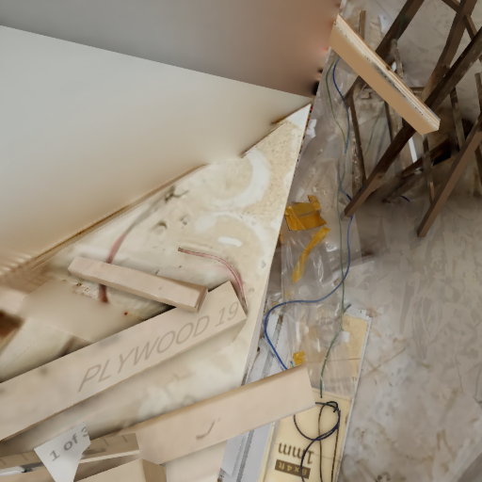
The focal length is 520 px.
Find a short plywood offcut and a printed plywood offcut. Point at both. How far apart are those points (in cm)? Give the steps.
Short plywood offcut: at (148, 281), depth ~ 59.1 cm
Printed plywood offcut: at (151, 347), depth ~ 57.9 cm
Gap in the image plane ~ 7.2 cm
Depth gap = 59.1 - 57.9 = 1.2 cm
Total distance = sqrt(gap in the image plane**2 + depth gap**2) = sqrt(7.2**2 + 1.2**2) = 7.3 cm
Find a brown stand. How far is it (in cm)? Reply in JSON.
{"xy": [437, 80], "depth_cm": 178.9}
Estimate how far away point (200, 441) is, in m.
0.549
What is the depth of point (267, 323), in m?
1.892
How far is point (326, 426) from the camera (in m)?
1.801
